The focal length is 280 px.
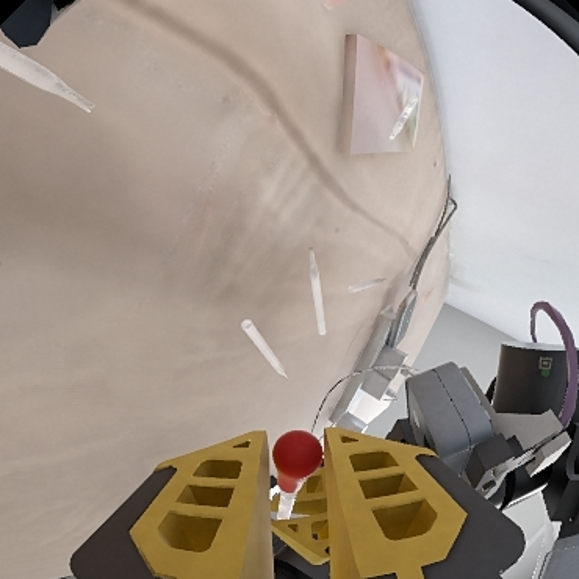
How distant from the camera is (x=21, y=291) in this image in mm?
69

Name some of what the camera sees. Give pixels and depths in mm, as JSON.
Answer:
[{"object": "red rubber bulb", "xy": [294, 445], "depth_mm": 70}, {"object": "pink rectangular block", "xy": [382, 79], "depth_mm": 161}]

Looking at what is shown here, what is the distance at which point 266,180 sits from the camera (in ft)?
0.470

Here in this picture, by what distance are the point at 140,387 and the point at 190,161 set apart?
11.5 centimetres

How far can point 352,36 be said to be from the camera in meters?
0.126

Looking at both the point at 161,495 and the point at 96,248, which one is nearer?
the point at 161,495

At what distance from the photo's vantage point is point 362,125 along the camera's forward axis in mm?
169

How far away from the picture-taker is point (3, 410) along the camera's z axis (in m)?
0.068

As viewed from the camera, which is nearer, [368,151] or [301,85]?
[301,85]

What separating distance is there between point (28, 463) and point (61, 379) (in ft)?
0.201

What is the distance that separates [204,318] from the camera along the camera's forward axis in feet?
0.490

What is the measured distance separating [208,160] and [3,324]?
0.109 meters

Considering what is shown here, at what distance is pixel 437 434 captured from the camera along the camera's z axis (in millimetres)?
79

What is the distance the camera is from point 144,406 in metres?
0.136

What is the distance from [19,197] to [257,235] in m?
0.120

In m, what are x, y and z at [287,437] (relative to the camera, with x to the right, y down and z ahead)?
(-0.001, 0.043, 0.073)

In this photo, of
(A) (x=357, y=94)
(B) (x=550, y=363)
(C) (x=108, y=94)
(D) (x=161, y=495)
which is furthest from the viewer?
(A) (x=357, y=94)

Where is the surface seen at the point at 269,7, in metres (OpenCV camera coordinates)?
(-0.011, -0.139, 0.088)
